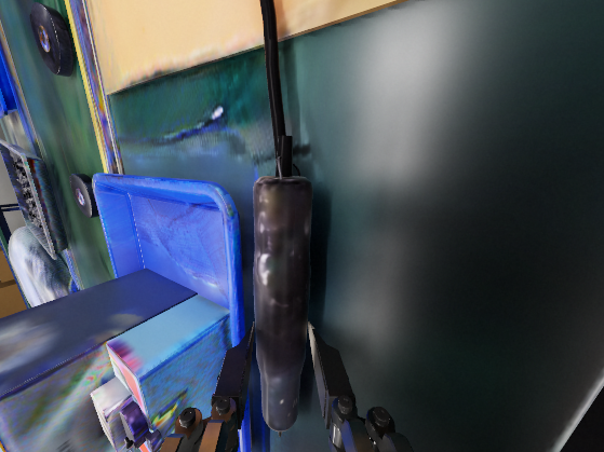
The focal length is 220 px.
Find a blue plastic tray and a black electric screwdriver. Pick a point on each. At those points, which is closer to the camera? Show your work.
Blue plastic tray: at (168, 227), depth: about 25.1 cm
Black electric screwdriver: at (286, 271), depth: about 12.3 cm
Compare the depths: 12.3 < 25.1
Answer: black electric screwdriver
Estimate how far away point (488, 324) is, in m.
0.10
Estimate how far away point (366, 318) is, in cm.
13.9
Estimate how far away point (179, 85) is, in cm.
18.4
